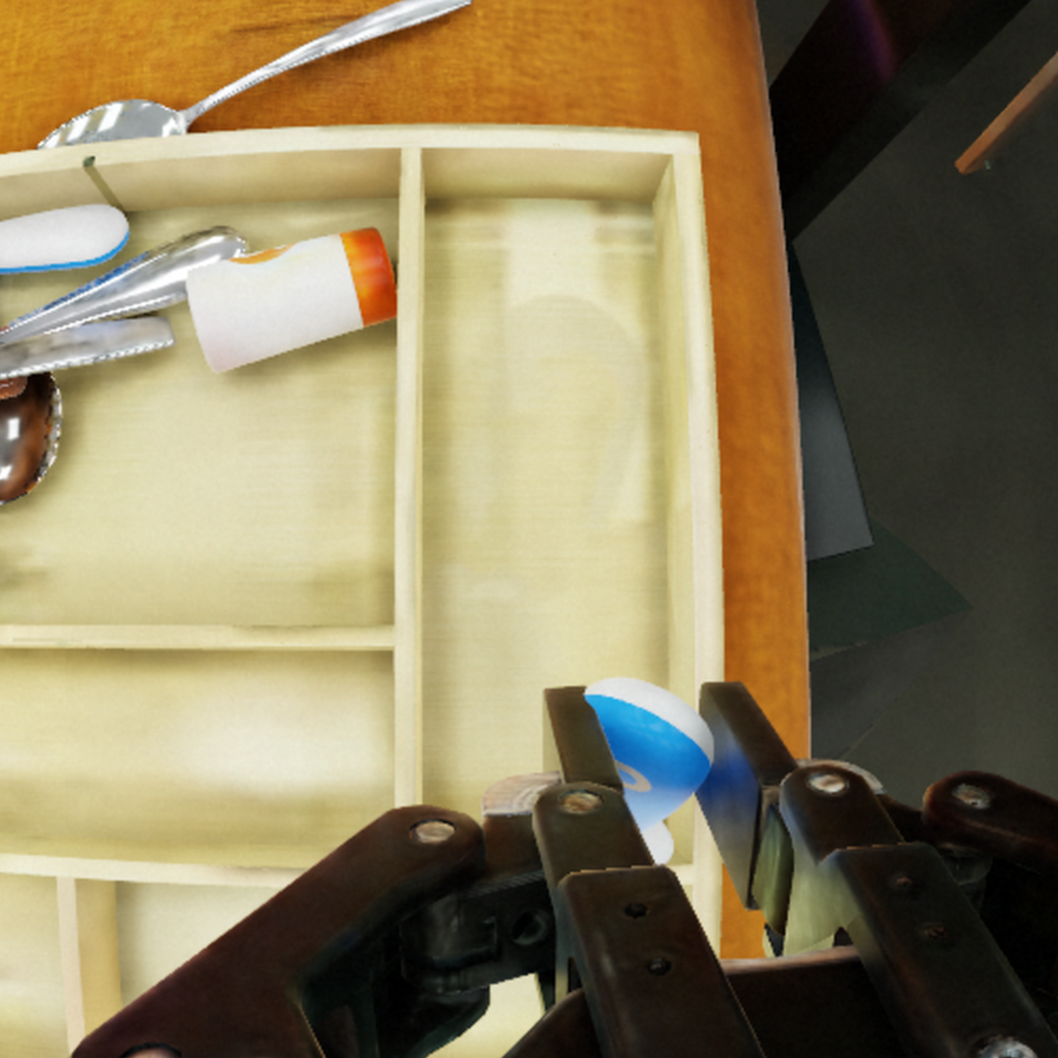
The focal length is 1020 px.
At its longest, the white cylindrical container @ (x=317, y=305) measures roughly 5.9 cm.
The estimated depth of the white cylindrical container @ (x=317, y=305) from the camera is 28.2 cm.
